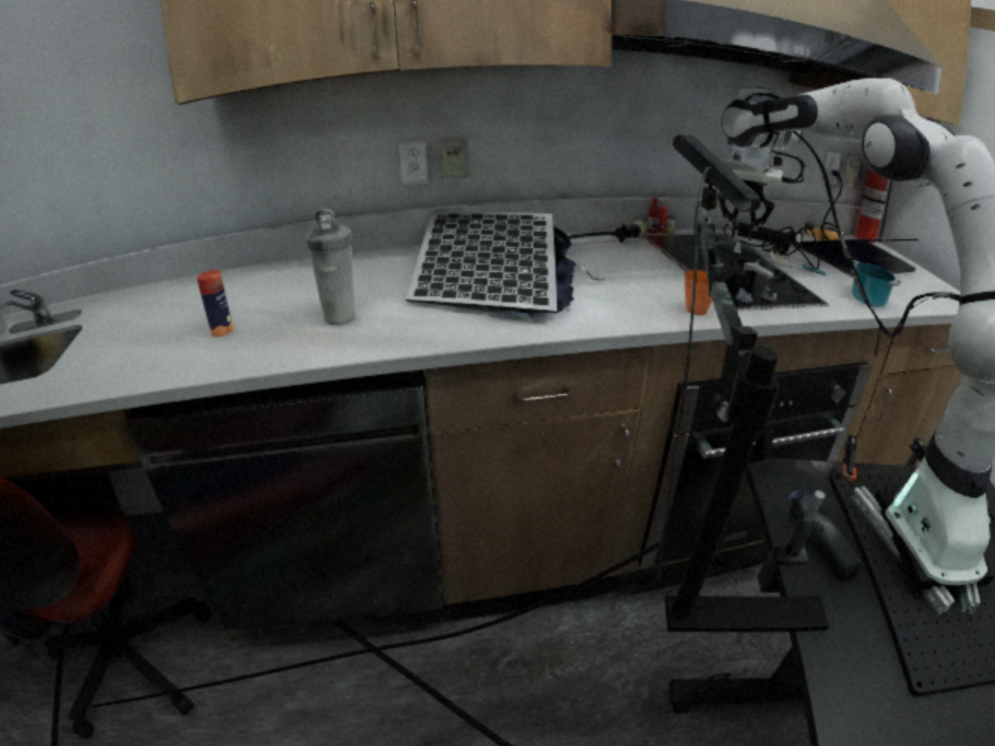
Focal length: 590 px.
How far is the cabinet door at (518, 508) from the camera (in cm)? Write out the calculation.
Real span: about 45.9 cm
Edge pixels: (436, 519), (624, 496)
Apparent span = sqrt((624 - 436)^2 + (519 - 496)^2) = 189 px
Depth = focal length * real span / apparent span = 590 * 45.9 / 189 = 143.3 cm
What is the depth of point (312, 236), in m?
1.078
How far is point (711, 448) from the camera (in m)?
1.246
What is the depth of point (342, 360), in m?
1.072
